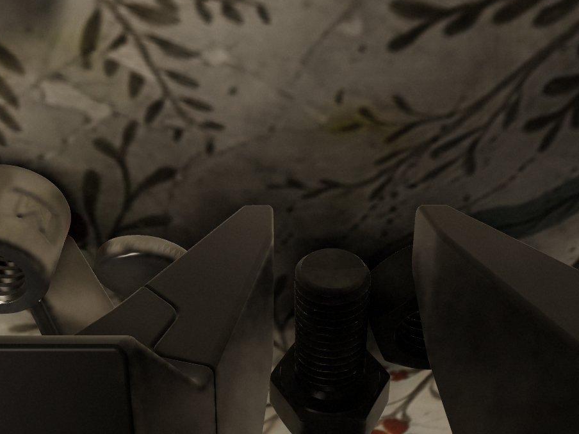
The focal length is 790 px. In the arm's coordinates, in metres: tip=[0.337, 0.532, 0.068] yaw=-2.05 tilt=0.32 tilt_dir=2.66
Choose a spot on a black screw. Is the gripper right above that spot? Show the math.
Black screw: pixel (335, 316)
Where the gripper would land: (335, 165)
Offset right in the image ≈ 0.000 m
Offset up in the image ≈ -0.020 m
Image right, in the arm's axes = (cos(yaw), sin(yaw)) = (cos(-2.05), sin(-2.05)) = (-0.461, -0.887)
Image up, in the arm's axes = (-sin(yaw), cos(yaw)) = (0.887, -0.461)
Move = offset right × image right + offset up × image up = 0.000 × (-0.461, -0.887) + (-0.020) × (0.887, -0.461) = (-0.018, 0.009) m
Goal = tip + move = (0.337, 0.532) + (-0.018, 0.009) = (0.319, 0.541) m
Length of the move = √((-0.018)² + 0.009²) = 0.02012 m
Lined up (within 0.02 m)? 0.02012 ≥ 0.02, so no
